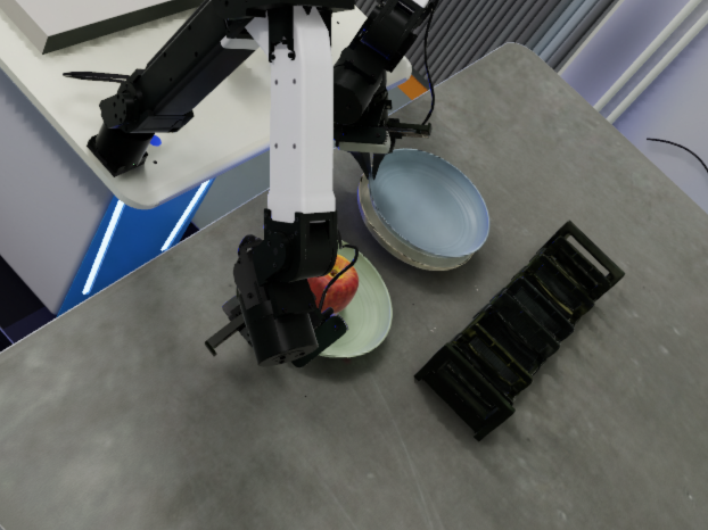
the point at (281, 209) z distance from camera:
0.92 m
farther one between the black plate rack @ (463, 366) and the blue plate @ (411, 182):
the blue plate
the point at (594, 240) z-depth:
1.62 m
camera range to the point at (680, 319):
1.60 m
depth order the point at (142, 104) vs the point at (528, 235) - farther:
the point at (528, 235)
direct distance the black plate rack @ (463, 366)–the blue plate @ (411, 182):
0.35 m
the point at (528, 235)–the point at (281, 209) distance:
0.72 m
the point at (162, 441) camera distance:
1.03 m
